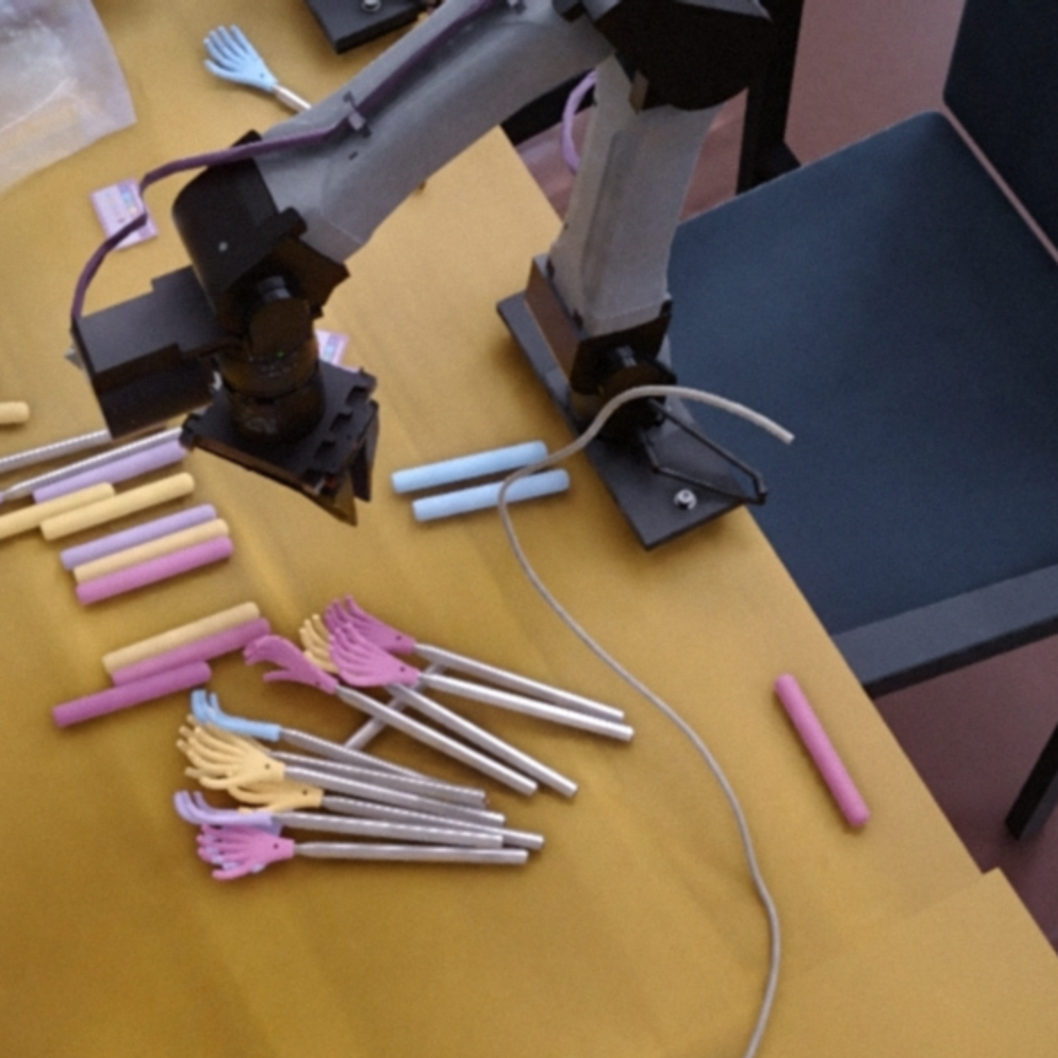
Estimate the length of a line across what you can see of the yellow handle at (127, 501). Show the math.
True size ≈ 10.3 cm
Opposite edges: (42, 530), (192, 480)
Apparent size = sqrt((192 - 42)^2 + (530 - 480)^2) = 158 px
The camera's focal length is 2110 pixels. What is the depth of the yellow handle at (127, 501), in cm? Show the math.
Distance from the camera = focal length * true size / apparent size = 2110 * 10.3 / 158 = 137.6 cm
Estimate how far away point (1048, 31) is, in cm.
165.2
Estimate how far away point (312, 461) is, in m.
1.210
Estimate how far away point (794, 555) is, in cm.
169.4
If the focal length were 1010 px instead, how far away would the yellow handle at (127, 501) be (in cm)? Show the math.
Distance from the camera = focal length * true size / apparent size = 1010 * 10.3 / 158 = 65.8 cm
